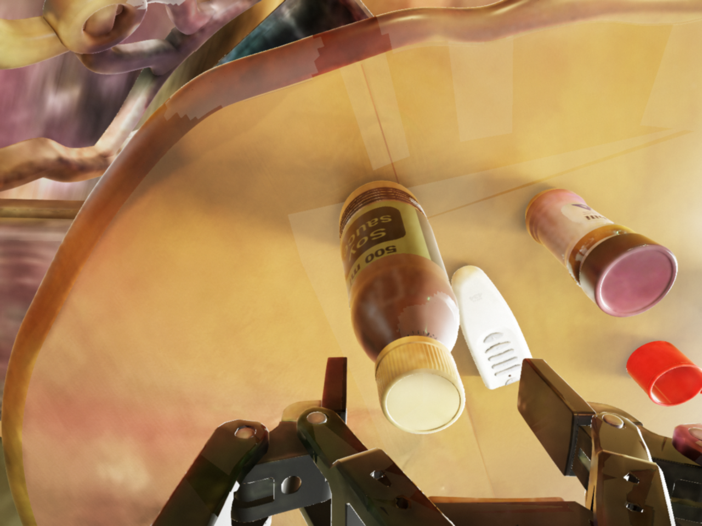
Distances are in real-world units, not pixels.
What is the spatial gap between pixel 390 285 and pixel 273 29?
470 millimetres

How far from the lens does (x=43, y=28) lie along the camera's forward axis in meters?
0.329

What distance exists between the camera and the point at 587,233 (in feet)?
0.893

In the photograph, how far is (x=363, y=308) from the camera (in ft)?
0.667

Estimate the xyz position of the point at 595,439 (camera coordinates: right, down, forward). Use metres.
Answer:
(0.061, 0.044, 0.107)

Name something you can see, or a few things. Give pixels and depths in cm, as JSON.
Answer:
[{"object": "red round container", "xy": [669, 386], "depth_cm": 41.8}, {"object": "dark sauce bottle", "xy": [409, 296], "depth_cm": 19.3}, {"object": "white remote control", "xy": [489, 314], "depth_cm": 36.7}]

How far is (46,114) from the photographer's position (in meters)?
1.028

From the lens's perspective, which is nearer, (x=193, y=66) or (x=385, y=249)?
(x=385, y=249)

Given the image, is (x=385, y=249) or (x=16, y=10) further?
(x=16, y=10)

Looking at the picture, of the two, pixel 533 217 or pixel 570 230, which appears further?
pixel 533 217

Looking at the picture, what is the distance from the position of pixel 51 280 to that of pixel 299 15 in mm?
410

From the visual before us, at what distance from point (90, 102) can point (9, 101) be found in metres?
0.190

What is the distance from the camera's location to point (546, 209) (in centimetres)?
32.2

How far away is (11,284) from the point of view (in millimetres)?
674

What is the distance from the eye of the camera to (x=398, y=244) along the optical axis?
230mm

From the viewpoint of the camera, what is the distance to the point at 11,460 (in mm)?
472

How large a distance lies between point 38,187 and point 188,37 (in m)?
0.869

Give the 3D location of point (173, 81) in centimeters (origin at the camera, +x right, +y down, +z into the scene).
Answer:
(-41.7, -42.6, 100.2)
